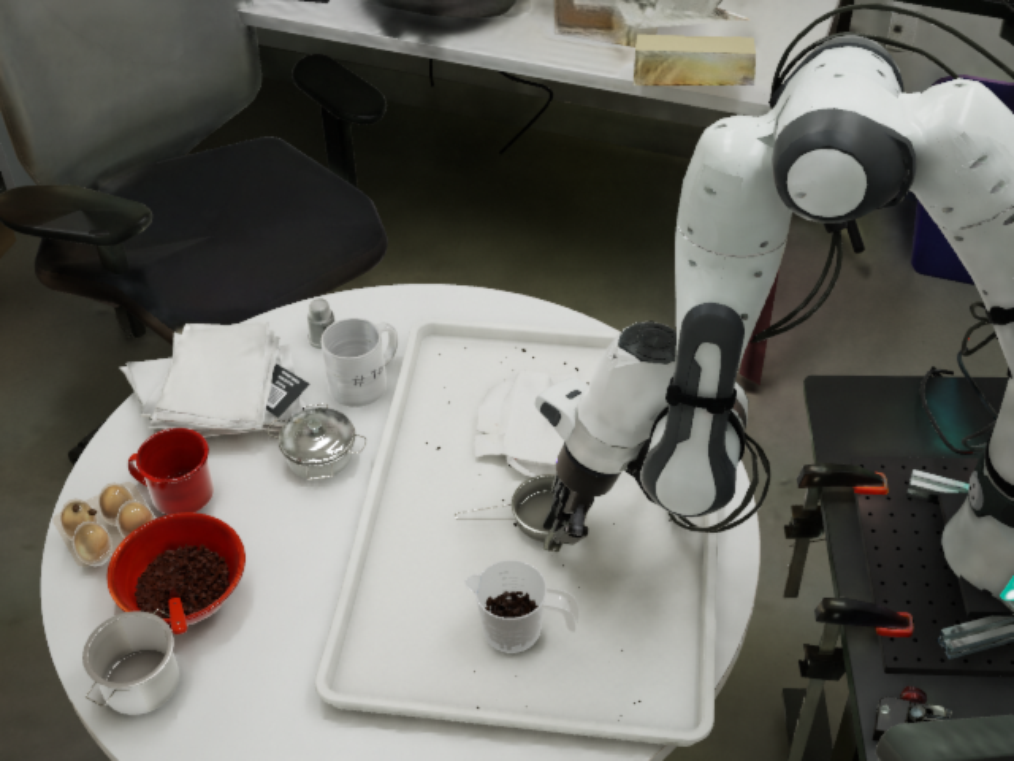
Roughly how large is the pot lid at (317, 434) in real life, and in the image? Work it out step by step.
True span: about 9.6 cm
Edge pixels: (280, 442), (353, 427)
Span in pixels = sqrt((353 - 280)^2 + (442 - 427)^2) = 75 px
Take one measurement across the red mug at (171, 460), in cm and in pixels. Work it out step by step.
True span: about 11.2 cm
Edge pixels: (152, 436), (205, 505)
Span in pixels = sqrt((205 - 152)^2 + (505 - 436)^2) = 87 px
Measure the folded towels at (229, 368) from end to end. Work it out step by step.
True span: about 12.7 cm
Edge pixels: (172, 362), (264, 373)
Span in pixels = sqrt((264 - 172)^2 + (373 - 362)^2) = 93 px
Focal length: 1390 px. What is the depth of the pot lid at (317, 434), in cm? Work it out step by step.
Depth = focal length * true span / span in pixels = 1390 * 9.6 / 75 = 177.9 cm
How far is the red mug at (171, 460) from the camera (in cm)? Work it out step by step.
Depth = focal length * true span / span in pixels = 1390 * 11.2 / 87 = 178.9 cm
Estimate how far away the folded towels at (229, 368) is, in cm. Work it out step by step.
Depth = focal length * true span / span in pixels = 1390 * 12.7 / 93 = 189.8 cm
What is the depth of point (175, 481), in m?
1.74
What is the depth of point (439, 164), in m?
3.51
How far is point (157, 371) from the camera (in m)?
1.94
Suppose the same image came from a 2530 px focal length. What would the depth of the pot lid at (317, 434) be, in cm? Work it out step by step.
Depth = focal length * true span / span in pixels = 2530 * 9.6 / 75 = 323.8 cm
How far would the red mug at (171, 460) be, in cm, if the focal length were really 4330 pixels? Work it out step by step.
Depth = focal length * true span / span in pixels = 4330 * 11.2 / 87 = 557.4 cm
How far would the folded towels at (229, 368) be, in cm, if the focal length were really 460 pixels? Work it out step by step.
Depth = focal length * true span / span in pixels = 460 * 12.7 / 93 = 62.8 cm
